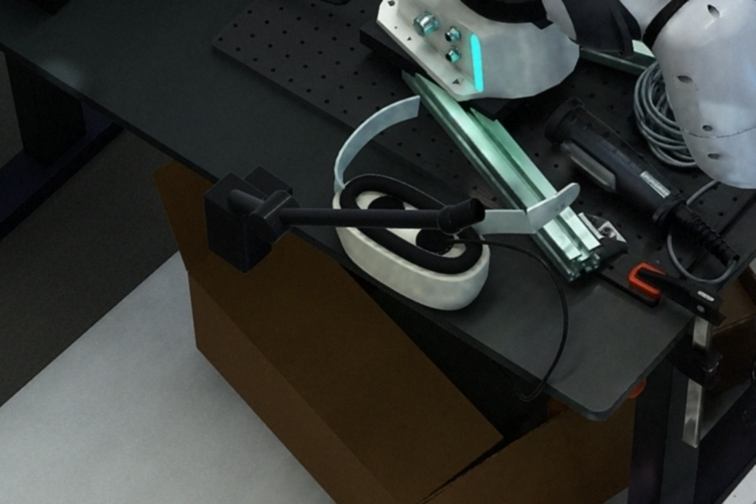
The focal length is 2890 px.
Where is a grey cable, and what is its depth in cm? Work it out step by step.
Location: (647, 101)
Edge pixels: (640, 75), (676, 166)
Size in pixels = sqrt((676 - 640)**2 + (166 - 75)**2) = 98 px
True size ~ 10.9 cm
Depth = focal length * true size / size in pixels = 2890 * 10.9 / 98 = 321.4 cm
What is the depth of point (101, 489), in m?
3.714
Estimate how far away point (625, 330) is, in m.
2.955
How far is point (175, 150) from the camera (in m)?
3.126
